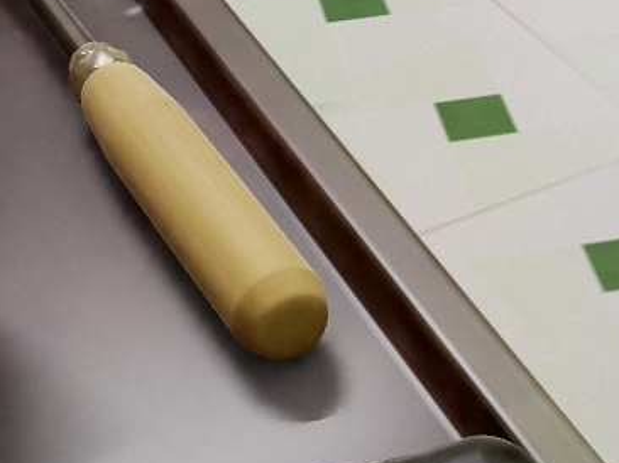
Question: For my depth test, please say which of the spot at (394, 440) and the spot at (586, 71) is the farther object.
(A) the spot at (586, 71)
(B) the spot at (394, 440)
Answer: A

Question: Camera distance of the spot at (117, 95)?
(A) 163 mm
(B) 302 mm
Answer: B

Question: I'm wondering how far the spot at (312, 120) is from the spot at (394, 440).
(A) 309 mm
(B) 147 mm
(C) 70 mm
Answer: C

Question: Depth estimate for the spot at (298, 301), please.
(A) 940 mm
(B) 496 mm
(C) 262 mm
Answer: C

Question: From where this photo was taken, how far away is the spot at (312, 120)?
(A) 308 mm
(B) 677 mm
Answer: A

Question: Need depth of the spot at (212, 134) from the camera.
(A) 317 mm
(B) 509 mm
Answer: A

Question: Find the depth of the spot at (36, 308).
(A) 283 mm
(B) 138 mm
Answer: A

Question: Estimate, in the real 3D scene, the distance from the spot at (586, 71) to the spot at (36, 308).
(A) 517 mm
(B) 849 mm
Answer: B

